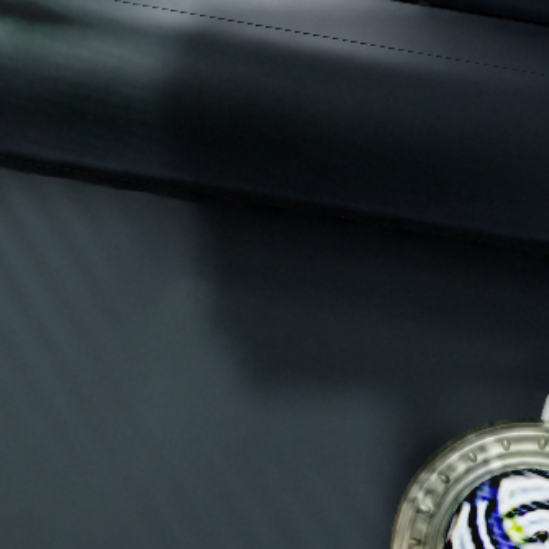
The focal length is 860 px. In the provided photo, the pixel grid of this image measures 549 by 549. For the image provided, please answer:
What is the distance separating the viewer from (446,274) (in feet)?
0.378

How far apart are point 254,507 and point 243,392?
0.015 metres

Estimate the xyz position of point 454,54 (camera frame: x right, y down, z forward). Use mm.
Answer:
(22, -27, 105)

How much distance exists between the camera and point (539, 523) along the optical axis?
0.356 ft

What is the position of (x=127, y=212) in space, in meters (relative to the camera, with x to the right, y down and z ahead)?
(-0.020, -0.008, 0.120)

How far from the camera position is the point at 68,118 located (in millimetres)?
113

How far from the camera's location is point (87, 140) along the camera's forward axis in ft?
0.372

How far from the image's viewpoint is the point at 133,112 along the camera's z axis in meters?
0.111

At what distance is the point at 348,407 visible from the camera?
0.115 m

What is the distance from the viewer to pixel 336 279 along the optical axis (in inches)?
4.59

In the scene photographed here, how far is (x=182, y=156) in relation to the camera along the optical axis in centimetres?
11.2

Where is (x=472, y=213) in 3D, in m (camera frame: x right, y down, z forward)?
(0.026, -0.008, 0.109)

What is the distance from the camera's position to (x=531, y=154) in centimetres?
10.6
